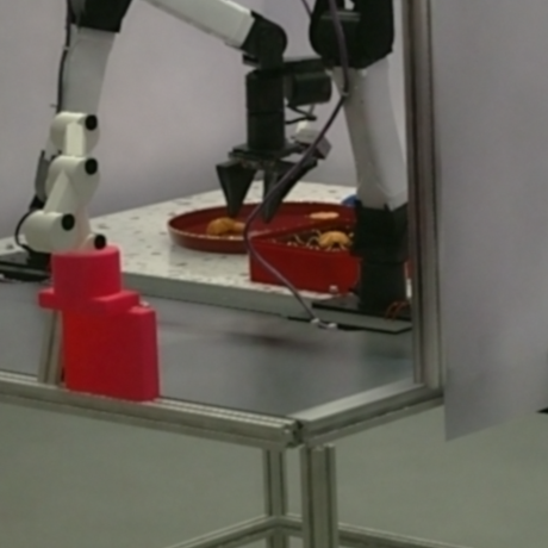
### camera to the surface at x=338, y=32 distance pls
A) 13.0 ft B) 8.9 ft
A

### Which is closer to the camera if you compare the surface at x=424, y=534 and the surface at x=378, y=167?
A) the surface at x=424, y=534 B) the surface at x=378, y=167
B

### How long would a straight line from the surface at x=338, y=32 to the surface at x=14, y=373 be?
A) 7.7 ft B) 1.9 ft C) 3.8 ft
B

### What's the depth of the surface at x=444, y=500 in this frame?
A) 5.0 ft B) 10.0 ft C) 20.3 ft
C

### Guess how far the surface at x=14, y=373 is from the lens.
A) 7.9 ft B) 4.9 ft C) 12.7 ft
C

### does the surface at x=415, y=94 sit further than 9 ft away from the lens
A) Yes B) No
A

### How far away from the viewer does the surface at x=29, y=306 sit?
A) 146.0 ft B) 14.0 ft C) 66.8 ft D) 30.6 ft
B

